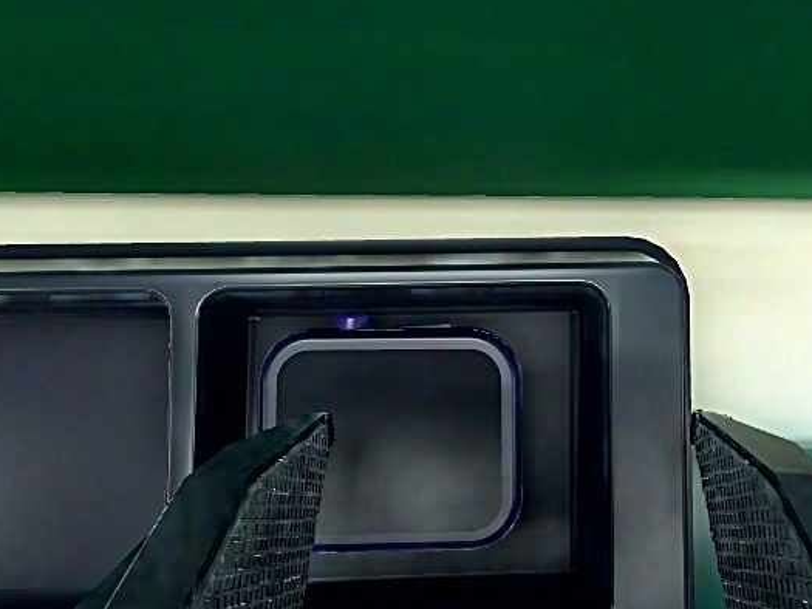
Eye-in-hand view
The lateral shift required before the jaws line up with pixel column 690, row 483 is 37 millimeters right.
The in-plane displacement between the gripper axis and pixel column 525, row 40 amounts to 4 millimeters right and 47 millimeters up.
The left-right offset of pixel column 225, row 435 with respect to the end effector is 50 millimeters left.
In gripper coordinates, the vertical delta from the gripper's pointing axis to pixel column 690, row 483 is 30 millimeters down.
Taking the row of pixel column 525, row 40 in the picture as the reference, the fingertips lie below it.
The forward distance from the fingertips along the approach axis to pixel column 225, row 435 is 15 millimeters.
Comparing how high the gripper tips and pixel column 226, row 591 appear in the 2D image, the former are higher.
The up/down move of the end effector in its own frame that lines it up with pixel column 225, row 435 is 14 millimeters down.
